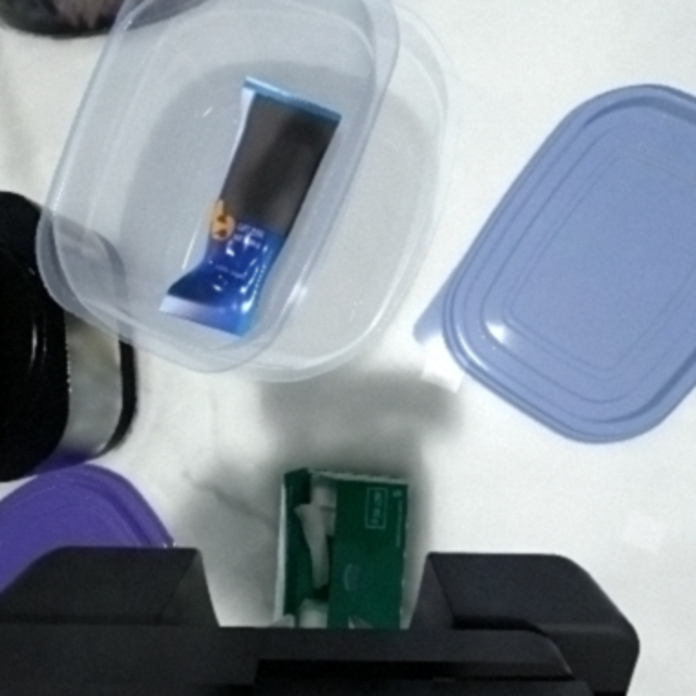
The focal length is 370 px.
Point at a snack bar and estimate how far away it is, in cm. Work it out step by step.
Pixel: (291, 132)
Edges: (201, 324), (295, 95)
Span in pixels = sqrt((295 - 201)**2 + (324 - 95)**2) = 248 px
Physical span ~ 12.5 cm
Distance from the camera = focal length * physical span / span in pixels = 370 * 12.5 / 248 = 18.6 cm
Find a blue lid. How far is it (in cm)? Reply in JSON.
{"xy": [667, 181], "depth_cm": 16.8}
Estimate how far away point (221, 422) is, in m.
0.20
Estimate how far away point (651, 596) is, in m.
0.17
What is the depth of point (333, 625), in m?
0.18
